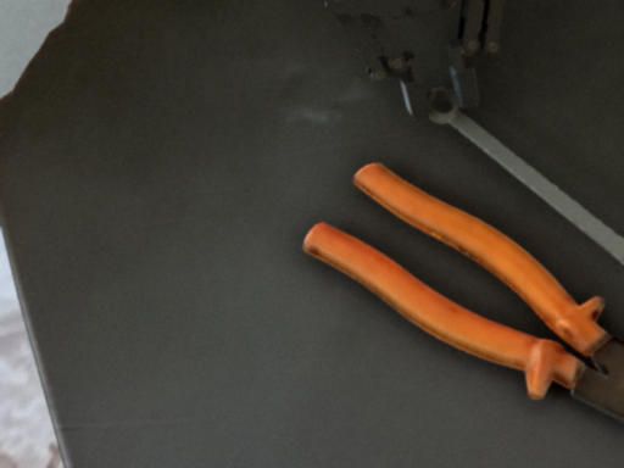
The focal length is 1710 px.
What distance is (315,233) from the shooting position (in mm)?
818

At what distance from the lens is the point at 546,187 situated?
0.81 metres

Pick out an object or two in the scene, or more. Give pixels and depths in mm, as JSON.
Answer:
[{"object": "orange handled pliers", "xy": [391, 285], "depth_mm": 804}, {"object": "small silver spanner", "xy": [586, 226], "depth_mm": 795}]

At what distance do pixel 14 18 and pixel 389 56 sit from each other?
0.77 meters

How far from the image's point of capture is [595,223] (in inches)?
31.28

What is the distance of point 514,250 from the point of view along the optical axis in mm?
805

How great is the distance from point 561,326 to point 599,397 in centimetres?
3.7

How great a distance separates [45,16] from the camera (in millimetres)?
1511

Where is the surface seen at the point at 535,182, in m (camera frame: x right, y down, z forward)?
(0.105, -0.024, 0.808)

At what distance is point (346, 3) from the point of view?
2.612ft

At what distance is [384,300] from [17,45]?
0.77m

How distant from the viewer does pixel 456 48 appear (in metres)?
0.81

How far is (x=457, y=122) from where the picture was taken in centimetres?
82.7

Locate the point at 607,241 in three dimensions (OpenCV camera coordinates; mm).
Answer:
(136, 4, 790)

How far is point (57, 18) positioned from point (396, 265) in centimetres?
77.4
